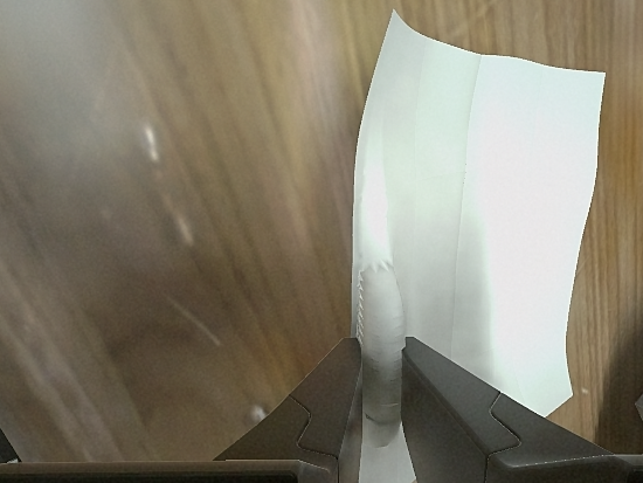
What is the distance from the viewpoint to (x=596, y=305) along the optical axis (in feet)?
0.699

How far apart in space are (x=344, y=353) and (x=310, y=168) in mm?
66

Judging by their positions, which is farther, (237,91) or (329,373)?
(237,91)

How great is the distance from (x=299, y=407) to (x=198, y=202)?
0.251ft

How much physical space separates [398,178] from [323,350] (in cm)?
7.2

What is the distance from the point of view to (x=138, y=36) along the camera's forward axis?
0.112 meters

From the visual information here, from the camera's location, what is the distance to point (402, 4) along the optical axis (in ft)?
0.451

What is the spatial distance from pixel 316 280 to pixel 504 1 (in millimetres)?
116

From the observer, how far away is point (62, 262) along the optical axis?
0.380ft

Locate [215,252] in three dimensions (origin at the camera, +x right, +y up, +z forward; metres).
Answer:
(-0.031, -0.003, 0.131)

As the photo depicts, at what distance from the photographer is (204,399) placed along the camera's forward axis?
0.140 m

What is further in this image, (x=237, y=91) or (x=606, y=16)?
(x=606, y=16)

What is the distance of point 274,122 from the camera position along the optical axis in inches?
5.10

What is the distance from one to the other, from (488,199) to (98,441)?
15.2 cm

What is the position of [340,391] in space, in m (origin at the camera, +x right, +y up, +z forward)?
(0.003, -0.025, 0.072)

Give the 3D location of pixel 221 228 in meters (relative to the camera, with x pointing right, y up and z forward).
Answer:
(-0.029, 0.004, 0.130)

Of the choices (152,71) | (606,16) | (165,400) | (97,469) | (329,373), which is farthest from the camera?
(606,16)

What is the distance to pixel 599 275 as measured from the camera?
208 mm

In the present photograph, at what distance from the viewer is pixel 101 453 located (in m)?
0.131

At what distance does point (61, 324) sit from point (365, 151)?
0.092 meters

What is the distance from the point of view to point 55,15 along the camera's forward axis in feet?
0.343

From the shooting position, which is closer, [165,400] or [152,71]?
[152,71]

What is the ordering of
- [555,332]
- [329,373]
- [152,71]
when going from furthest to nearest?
[555,332] > [152,71] > [329,373]
